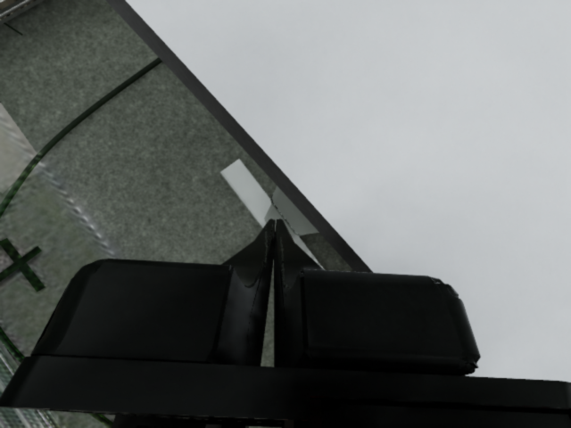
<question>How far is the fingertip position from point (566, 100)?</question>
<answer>0.121 m</answer>
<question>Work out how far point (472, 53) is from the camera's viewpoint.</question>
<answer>0.101 m</answer>
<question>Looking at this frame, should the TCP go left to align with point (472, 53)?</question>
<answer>No</answer>
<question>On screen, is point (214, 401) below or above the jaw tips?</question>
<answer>Below</answer>
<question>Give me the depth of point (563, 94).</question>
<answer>0.104 m</answer>
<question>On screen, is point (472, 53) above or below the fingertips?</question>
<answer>Above</answer>
